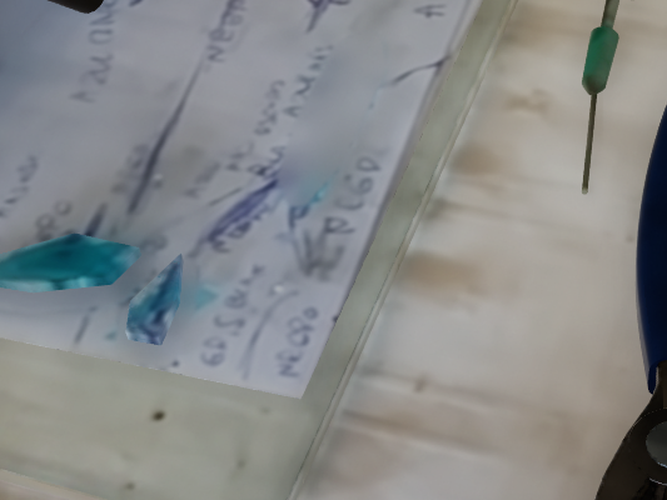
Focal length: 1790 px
The distance between the camera and the syringe at (x=598, y=58) comes out to 43.1 cm.
The Euclidean distance from the syringe at (x=598, y=58) to the point at (x=636, y=423) measures 11.0 cm.
The real-world distance between the point at (x=660, y=391) and the point at (x=423, y=200) is approximately 7.8 cm.
The distance from the camera to the point at (x=40, y=268) is 40.6 cm.
